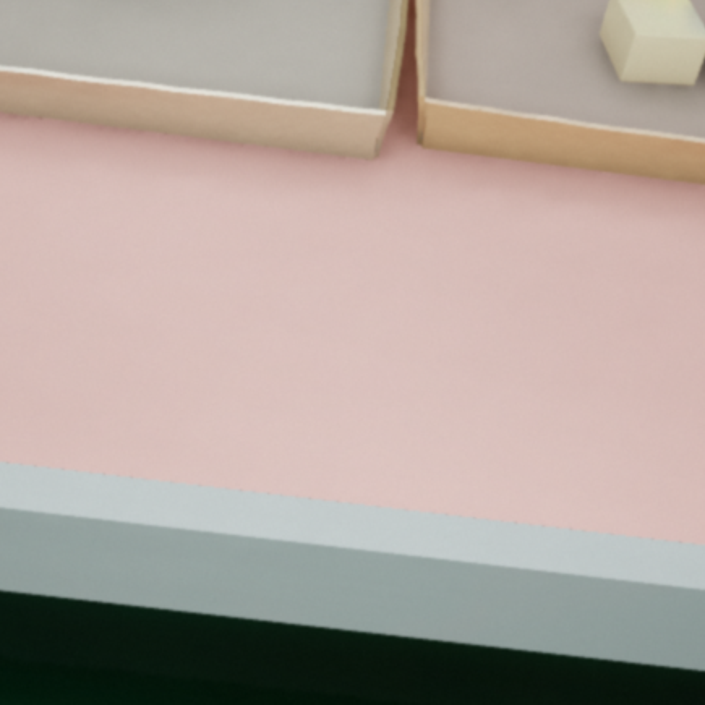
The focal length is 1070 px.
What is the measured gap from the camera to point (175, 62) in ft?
1.42

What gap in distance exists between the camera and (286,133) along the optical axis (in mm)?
411

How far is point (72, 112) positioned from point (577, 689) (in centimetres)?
58.4

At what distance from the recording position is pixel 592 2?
50.7 cm

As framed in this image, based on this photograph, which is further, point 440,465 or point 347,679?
point 347,679

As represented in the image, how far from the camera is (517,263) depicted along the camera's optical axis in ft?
1.26

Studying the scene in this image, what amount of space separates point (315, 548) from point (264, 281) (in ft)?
0.35

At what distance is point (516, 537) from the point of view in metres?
0.30

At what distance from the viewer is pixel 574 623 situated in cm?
31.5

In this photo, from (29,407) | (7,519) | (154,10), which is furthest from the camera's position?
(154,10)

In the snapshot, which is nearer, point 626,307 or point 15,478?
point 15,478

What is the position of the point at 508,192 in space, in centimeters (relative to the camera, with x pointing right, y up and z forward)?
(6.0, 6.2, 41.4)

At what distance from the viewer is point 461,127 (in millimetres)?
418

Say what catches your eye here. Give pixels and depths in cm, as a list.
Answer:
- tray (287, 60): 44.2 cm

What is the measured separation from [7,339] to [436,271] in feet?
0.48

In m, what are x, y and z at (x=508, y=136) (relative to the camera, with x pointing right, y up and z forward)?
(0.061, 0.085, 0.420)

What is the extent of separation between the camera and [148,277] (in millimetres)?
360

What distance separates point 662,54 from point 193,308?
23.6cm
